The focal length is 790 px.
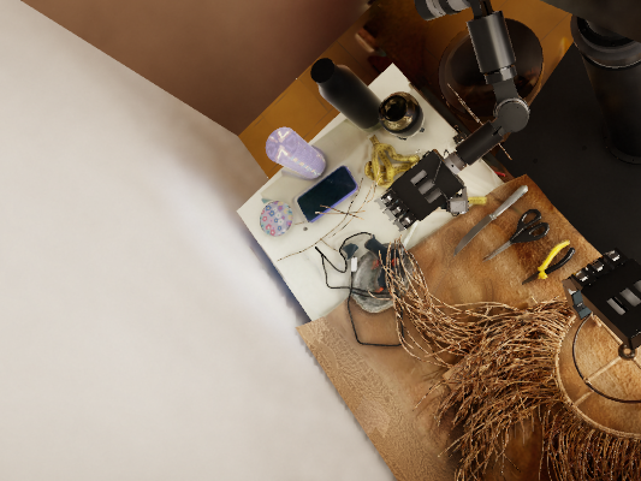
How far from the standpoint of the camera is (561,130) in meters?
2.061

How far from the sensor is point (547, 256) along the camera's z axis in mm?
1714

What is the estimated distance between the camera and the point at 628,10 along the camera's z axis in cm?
118.0

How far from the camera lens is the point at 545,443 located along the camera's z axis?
5.389ft

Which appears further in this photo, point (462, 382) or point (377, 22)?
point (377, 22)

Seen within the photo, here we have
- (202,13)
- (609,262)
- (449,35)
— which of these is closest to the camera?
(609,262)

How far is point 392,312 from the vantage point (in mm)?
1854

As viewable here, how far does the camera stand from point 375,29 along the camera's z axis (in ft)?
9.365

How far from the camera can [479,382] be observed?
1716 mm

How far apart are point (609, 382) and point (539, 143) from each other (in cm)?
71.4

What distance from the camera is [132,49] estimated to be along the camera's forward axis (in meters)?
2.411

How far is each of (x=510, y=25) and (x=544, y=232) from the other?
82.5 cm

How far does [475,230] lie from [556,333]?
291 millimetres

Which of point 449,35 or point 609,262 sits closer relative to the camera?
point 609,262

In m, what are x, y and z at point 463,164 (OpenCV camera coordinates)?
(0.296, -0.158, 1.631)

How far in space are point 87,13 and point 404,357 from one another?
1.317 m

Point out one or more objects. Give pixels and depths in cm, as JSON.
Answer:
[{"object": "black flask", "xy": [354, 98], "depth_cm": 181.7}, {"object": "knife", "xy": [470, 232], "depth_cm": 180.8}, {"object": "yellow tape measure", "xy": [387, 168], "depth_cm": 193.3}, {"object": "phone", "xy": [338, 184], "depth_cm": 198.8}]

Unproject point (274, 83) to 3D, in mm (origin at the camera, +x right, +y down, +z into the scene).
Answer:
(-170, -582, 2911)
